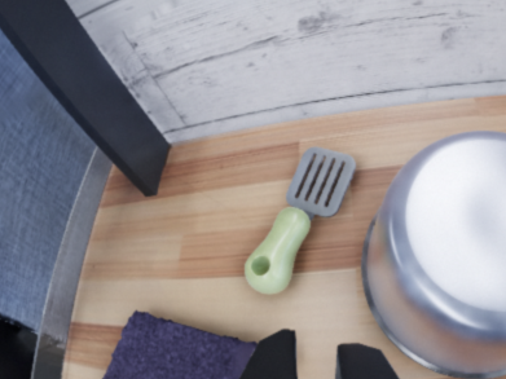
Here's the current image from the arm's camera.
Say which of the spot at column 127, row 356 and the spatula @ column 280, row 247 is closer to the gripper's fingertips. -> spatula @ column 280, row 247
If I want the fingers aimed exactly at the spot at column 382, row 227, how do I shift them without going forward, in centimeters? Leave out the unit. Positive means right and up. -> +2.7, +2.9
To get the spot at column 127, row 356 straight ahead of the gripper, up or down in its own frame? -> down
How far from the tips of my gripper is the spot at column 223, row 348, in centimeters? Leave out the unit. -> 6.8
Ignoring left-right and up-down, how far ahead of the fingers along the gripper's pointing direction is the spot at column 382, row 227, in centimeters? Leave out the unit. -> 4.5
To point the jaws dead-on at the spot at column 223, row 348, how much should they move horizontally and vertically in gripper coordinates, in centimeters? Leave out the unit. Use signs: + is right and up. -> -4.3, -3.3
